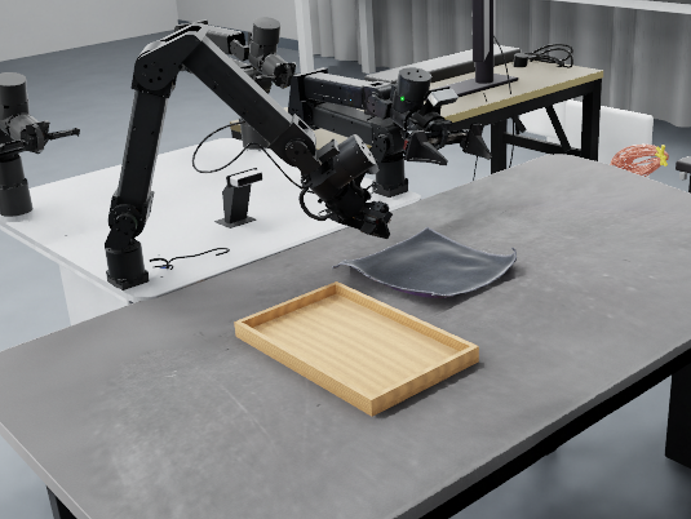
Taking depth into account, the surface at (632, 406) and the dark grey cloth at (450, 265) are 4 feet apart.
The wooden tray wall at (315, 369) is at a depth of 4 feet.
Depth-wise, of the dark grey cloth at (450, 265) and the surface at (629, 384), the nearer is the surface at (629, 384).
The direct distance between the surface at (229, 171) and the wooden tray wall at (315, 369) works out to 3 feet.
